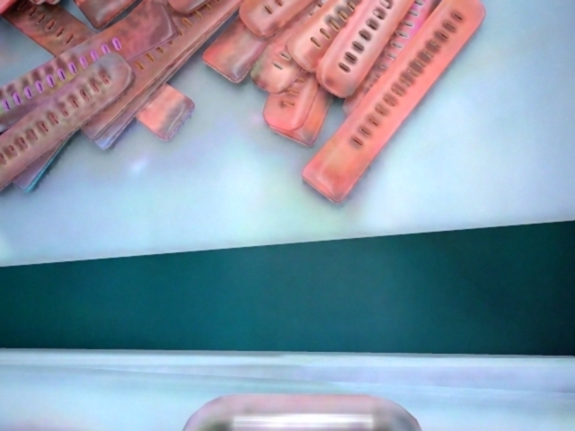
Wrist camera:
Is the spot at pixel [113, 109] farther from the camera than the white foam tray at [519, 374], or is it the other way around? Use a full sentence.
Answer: Of the spot at pixel [113, 109] and the white foam tray at [519, 374], the more distant from the viewpoint is the spot at pixel [113, 109].
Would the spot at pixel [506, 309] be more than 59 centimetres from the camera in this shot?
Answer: Nope.
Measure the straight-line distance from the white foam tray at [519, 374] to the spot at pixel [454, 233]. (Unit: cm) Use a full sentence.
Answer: The segment joining the white foam tray at [519, 374] and the spot at pixel [454, 233] has a length of 6.1 centimetres.
